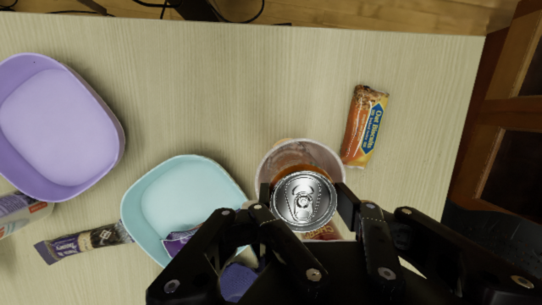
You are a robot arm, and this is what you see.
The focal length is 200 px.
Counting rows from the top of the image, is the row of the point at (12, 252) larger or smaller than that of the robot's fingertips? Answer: larger
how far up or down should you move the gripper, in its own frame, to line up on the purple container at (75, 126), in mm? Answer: up 40 mm
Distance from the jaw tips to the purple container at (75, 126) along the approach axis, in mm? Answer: ~142 mm
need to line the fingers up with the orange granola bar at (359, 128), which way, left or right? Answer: right
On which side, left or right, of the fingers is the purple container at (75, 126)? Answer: left
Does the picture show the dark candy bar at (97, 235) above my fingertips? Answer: no
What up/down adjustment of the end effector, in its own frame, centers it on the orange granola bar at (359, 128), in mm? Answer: up 39 mm
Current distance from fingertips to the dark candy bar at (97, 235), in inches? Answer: ~14 in
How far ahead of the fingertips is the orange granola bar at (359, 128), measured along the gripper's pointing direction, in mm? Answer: ~125 mm
